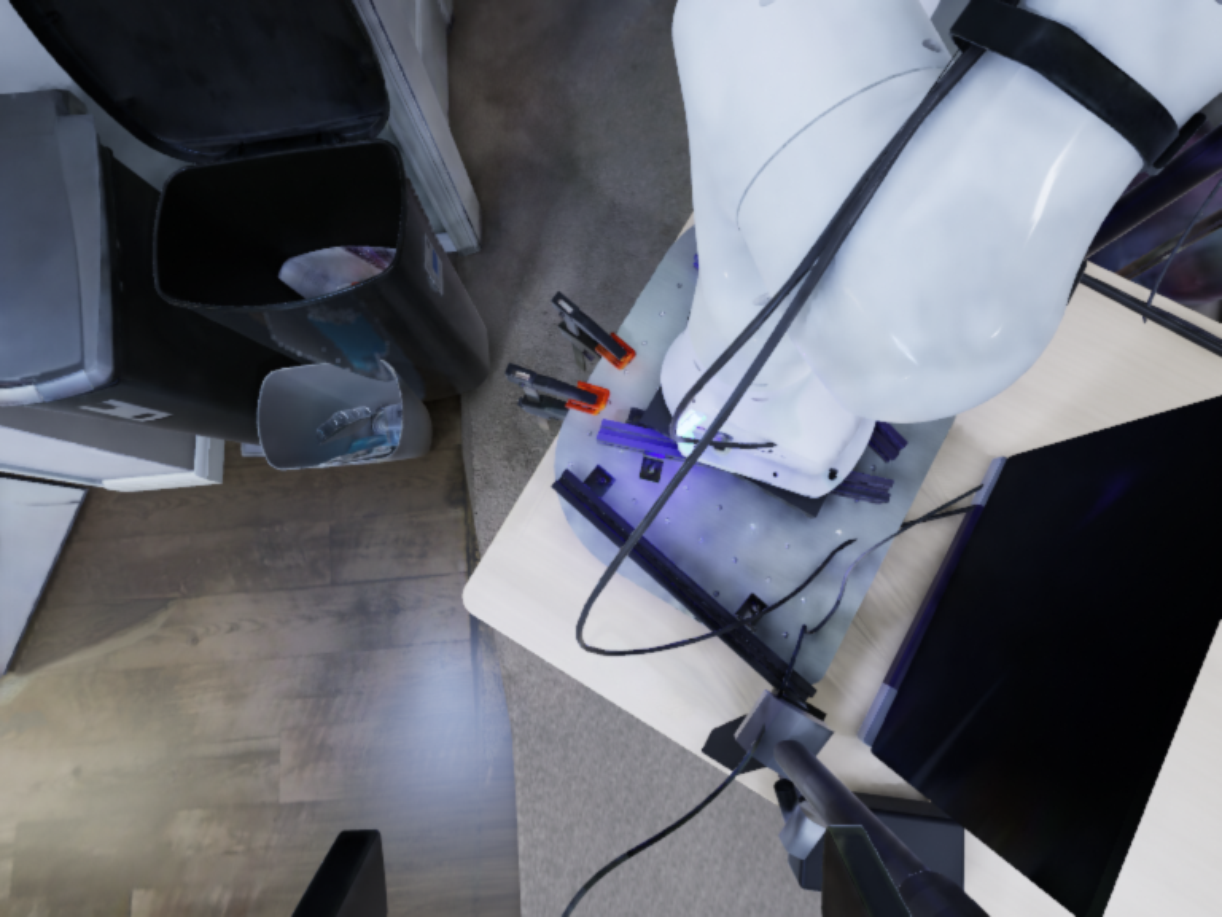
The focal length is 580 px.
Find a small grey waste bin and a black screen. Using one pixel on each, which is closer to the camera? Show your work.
Small grey waste bin: at (288, 405), depth ≈ 119.4 cm
Black screen: at (1106, 610), depth ≈ 38.1 cm
Depths: 38.1 < 119.4
Answer: black screen
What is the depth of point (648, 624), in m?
0.609
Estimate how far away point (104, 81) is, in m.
0.820
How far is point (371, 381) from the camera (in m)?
1.238
